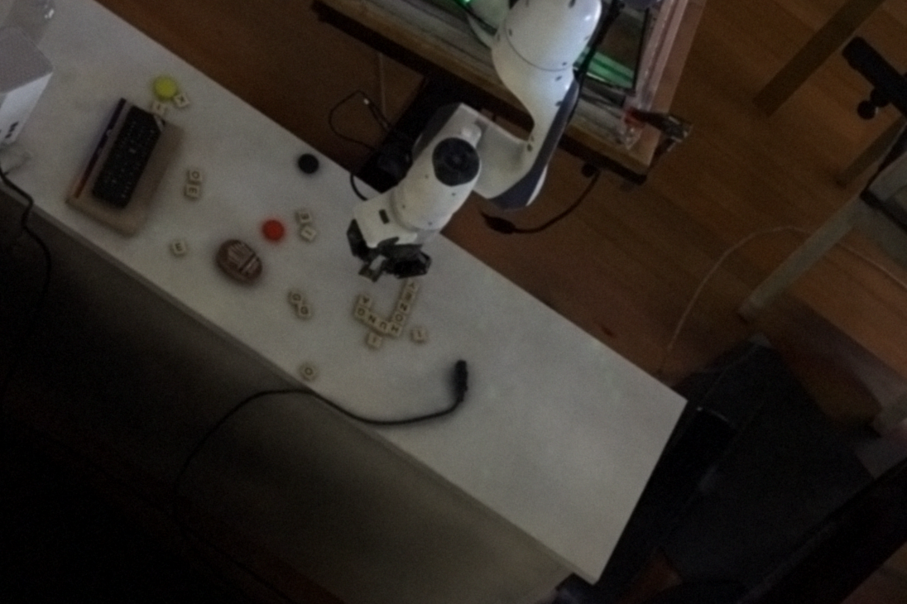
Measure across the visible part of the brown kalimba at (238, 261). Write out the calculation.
Real size: about 7.1 cm
Endpoints: (220, 247), (258, 276)
Size in the image = sqrt((258 - 220)^2 + (276 - 247)^2) = 48 px
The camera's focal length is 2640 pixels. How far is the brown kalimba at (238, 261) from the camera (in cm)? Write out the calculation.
Depth = focal length * real size / size in the image = 2640 * 7.1 / 48 = 390.5 cm
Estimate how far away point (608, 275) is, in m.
4.885
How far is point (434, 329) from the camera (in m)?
3.946
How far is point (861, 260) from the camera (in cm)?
512.0
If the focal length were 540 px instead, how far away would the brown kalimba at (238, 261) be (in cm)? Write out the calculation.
Depth = focal length * real size / size in the image = 540 * 7.1 / 48 = 79.9 cm
